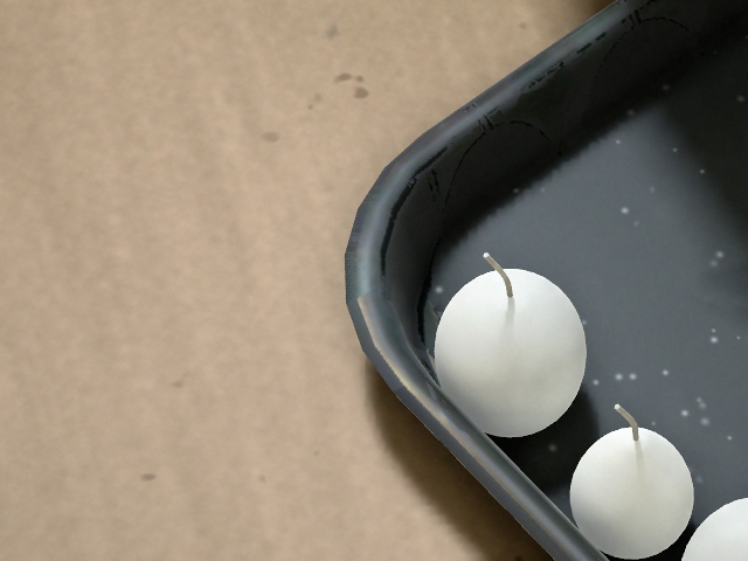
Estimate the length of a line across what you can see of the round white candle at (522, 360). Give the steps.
Real size ≈ 3.2 cm
Endpoints: (447, 306), (574, 397)
Size in the image = sqrt((574 - 447)^2 + (397 - 306)^2) = 156 px
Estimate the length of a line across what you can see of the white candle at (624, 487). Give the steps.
Real size ≈ 2.5 cm
Endpoints: (580, 458), (685, 528)
Size in the image = sqrt((685 - 580)^2 + (528 - 458)^2) = 126 px
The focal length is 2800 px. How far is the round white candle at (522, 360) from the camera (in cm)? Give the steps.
Distance from the camera = focal length * real size / size in the image = 2800 * 3.2 / 156 = 57.4 cm
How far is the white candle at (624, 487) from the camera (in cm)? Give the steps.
Distance from the camera = focal length * real size / size in the image = 2800 * 2.5 / 126 = 55.6 cm
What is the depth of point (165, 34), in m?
0.650
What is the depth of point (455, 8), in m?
0.651
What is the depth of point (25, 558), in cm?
57.8
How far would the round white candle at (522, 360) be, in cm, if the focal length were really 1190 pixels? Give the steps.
Distance from the camera = focal length * real size / size in the image = 1190 * 3.2 / 156 = 24.4 cm
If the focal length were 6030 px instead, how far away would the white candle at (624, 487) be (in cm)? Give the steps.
Distance from the camera = focal length * real size / size in the image = 6030 * 2.5 / 126 = 119.6 cm
